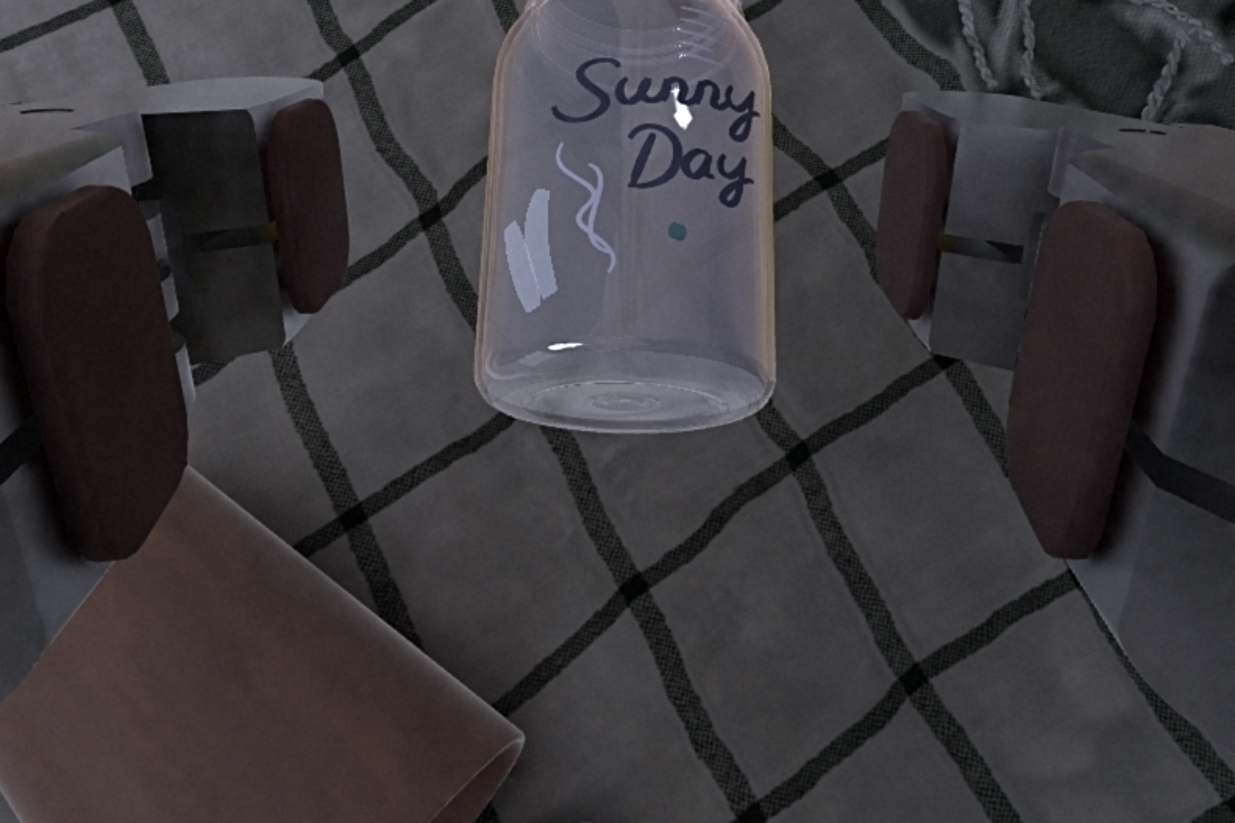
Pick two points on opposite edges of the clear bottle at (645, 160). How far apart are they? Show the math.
Physical size ≈ 6.6 cm
Opposite edges: (487, 160), (772, 160)
Size in pixels = 772 − 487 = 285 px
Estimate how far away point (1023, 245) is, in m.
0.11
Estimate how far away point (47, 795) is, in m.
0.15
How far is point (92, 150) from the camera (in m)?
0.08
